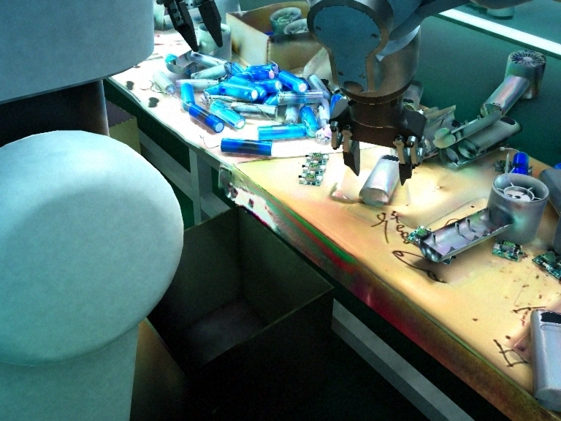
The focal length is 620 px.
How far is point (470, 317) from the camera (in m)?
0.546
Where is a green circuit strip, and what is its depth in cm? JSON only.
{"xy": [548, 263], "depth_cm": 60.6}
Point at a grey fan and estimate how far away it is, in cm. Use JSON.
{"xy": [529, 63], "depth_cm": 93.2}
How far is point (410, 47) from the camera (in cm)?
47.3
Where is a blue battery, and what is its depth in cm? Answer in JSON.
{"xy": [521, 162], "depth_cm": 72.3}
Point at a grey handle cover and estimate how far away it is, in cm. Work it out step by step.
Position in the image: (388, 178)
Edge pixels: (370, 173), (395, 187)
Size in the image = √((395 - 370)² + (187 - 173)²) = 29 px
True size ≈ 3.3 cm
Distance from the camera = focal length · true size / size in the image = 620 · 3.3 / 29 = 70.6 cm
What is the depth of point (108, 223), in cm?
33.8
